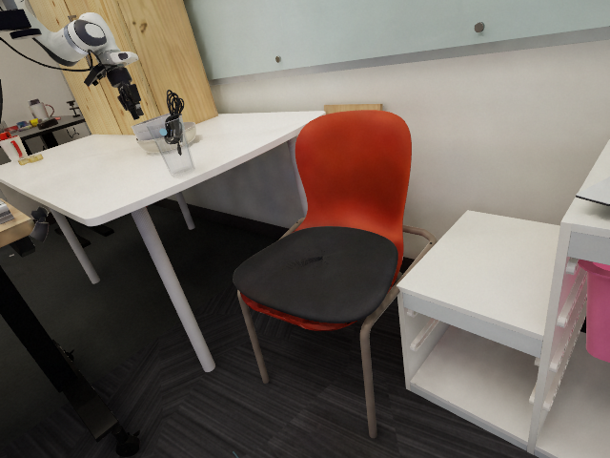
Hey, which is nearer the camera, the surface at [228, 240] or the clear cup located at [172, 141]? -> clear cup located at [172, 141]
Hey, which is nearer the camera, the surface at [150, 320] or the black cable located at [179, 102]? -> black cable located at [179, 102]
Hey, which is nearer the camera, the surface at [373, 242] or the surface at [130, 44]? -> surface at [373, 242]
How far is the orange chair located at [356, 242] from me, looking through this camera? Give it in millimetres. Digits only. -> 1125
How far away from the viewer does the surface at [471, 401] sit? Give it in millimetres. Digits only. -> 1026
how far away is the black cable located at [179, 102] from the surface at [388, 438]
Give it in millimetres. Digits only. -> 1057
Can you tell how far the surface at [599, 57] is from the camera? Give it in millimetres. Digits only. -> 898
